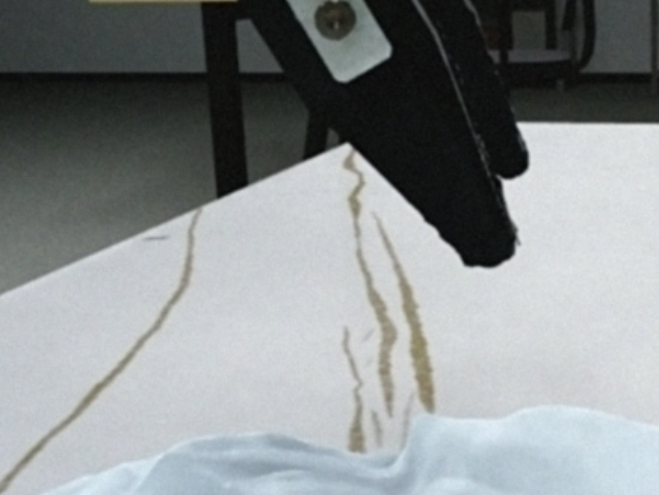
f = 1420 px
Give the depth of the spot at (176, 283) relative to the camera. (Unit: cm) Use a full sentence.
Relative to the camera, the spot at (176, 283) sits at a depth of 52.7 cm.
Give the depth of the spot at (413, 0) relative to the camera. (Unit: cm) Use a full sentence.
Relative to the camera, the spot at (413, 0) sits at a depth of 19.9 cm.
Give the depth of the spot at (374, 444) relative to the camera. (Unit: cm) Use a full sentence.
Relative to the camera, the spot at (374, 444) sits at a depth of 34.9 cm.
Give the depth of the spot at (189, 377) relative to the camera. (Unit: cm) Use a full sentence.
Relative to the camera, the spot at (189, 377) sits at a depth of 41.4 cm.
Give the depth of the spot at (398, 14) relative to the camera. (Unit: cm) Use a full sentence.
Relative to the camera, the spot at (398, 14) sits at a depth of 19.8 cm.
